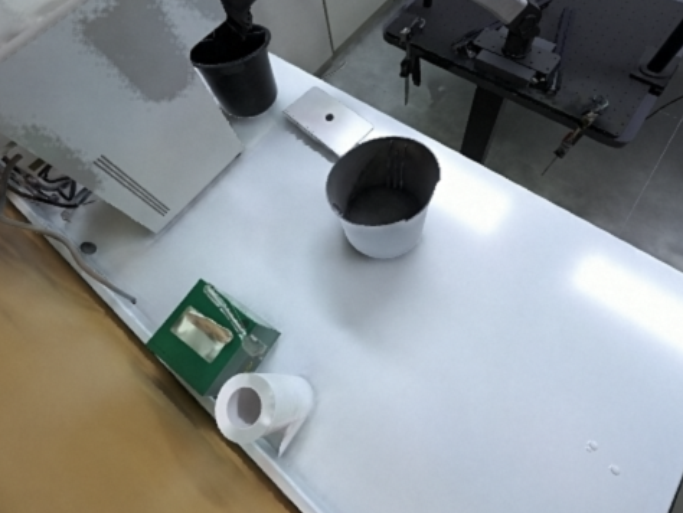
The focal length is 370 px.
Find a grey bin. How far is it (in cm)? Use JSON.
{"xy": [399, 195], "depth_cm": 69.0}
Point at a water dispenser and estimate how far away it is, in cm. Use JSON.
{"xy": [51, 25], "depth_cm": 40.6}
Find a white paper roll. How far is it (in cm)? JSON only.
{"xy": [245, 405], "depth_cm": 42.1}
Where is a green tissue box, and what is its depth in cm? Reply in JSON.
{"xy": [199, 355], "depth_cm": 49.4}
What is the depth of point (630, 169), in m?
1.613
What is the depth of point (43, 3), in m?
0.414
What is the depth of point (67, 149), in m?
0.488
